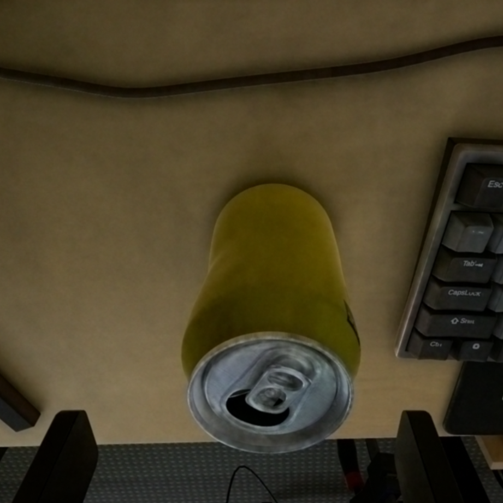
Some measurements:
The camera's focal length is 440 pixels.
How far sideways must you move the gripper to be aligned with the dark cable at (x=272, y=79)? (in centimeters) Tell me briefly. Probably 0.8 centimeters right.
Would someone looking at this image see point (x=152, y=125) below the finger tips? Nope.
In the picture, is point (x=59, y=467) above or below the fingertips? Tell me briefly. Point (x=59, y=467) appears below the fingertips in the picture.
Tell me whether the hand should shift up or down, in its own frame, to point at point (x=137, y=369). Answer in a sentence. Go down.
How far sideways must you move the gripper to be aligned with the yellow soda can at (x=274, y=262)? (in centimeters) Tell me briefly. Probably 0.9 centimeters right.
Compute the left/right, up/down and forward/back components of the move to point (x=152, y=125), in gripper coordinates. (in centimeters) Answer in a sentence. Shift 5.1 centimeters left, 5.3 centimeters up and 12.9 centimeters forward.
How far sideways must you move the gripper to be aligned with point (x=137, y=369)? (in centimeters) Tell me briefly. Probably 8.5 centimeters left.
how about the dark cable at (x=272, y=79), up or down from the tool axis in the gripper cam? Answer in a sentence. That's a move up.
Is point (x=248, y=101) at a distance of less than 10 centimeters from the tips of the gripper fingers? Nope.
